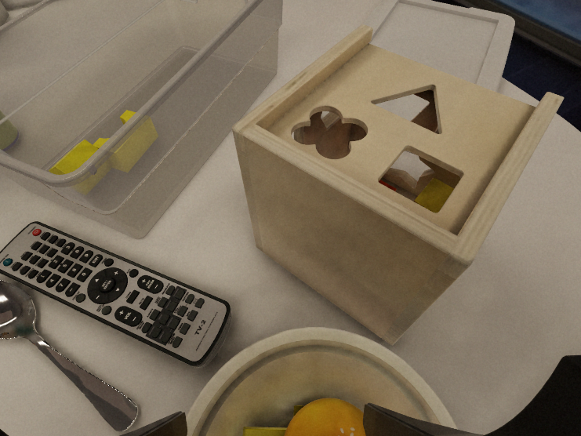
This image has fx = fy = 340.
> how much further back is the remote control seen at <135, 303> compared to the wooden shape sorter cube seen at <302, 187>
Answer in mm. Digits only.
73
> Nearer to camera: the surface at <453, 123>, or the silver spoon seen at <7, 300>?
surface at <453, 123>
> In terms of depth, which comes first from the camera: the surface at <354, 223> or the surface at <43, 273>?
surface at <354, 223>
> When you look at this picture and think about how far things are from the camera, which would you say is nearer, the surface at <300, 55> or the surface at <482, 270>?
surface at <482, 270>
